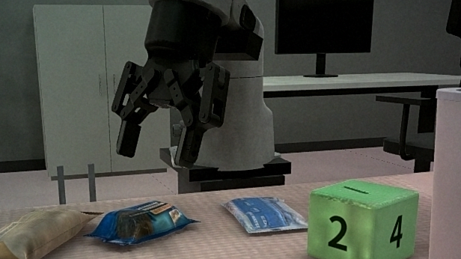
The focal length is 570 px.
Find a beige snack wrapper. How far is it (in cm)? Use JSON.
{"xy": [23, 234], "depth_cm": 52.5}
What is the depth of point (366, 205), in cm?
49.2
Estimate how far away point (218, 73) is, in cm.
55.6
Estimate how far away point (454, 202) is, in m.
0.387
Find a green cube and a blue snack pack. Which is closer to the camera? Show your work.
Green cube: at (342, 218), depth ≈ 51.3 cm
Blue snack pack: at (144, 221), depth ≈ 60.1 cm
Comparison: 51.3 < 60.1
Answer: green cube
